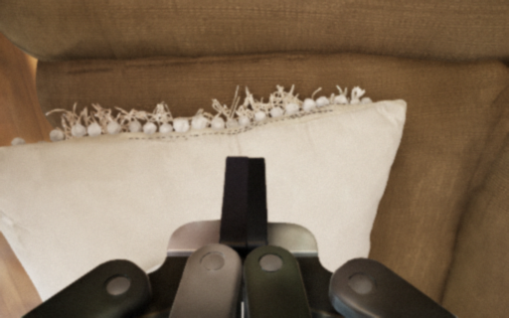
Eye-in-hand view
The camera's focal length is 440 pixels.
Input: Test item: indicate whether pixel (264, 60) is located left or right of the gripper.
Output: Right
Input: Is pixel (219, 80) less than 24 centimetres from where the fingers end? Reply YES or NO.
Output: NO
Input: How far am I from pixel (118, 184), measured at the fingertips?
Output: 35 centimetres
